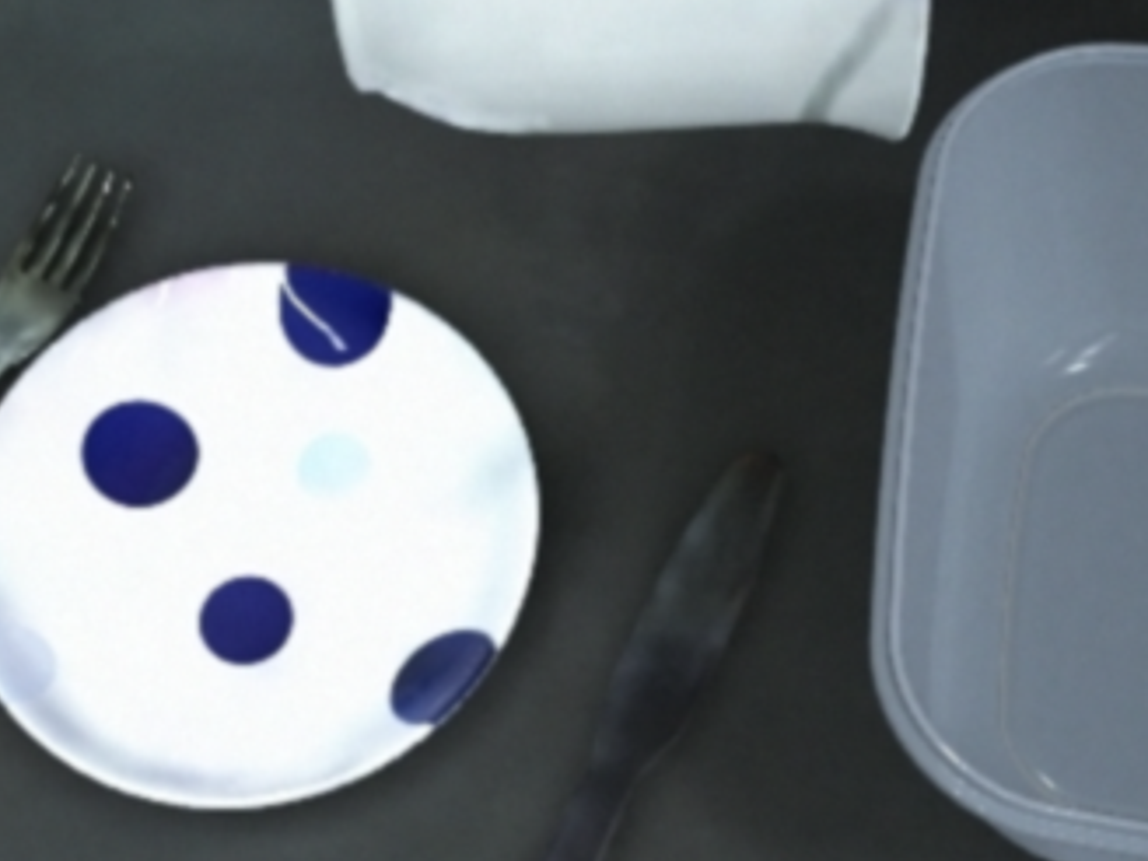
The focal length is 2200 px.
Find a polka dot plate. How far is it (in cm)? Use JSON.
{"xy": [271, 617], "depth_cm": 52.0}
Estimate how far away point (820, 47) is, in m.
0.36
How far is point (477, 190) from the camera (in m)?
0.56
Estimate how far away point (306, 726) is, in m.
0.50
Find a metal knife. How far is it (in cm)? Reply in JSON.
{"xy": [649, 680], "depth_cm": 50.5}
